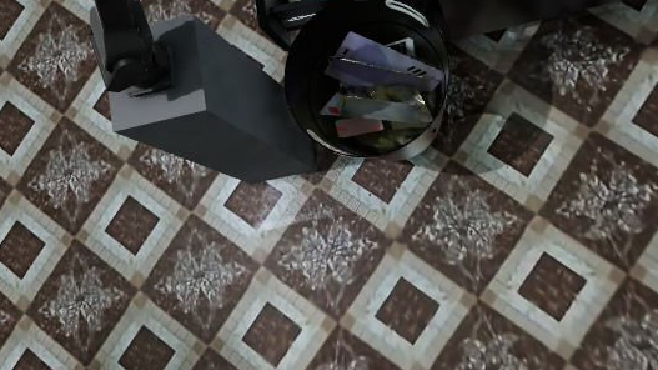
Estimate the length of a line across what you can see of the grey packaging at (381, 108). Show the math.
Real size ≈ 17.0 cm
Edges: (327, 103), (420, 113)
Size in the image = sqrt((420 - 327)^2 + (113 - 103)^2) = 94 px
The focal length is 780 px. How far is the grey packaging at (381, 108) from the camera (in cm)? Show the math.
Distance from the camera = focal length * real size / size in the image = 780 * 17.0 / 94 = 141.1 cm
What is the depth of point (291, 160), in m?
1.450
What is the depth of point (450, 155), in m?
1.526
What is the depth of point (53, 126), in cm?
171.9
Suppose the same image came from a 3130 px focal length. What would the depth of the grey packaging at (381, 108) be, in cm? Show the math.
Distance from the camera = focal length * real size / size in the image = 3130 * 17.0 / 94 = 566.1 cm
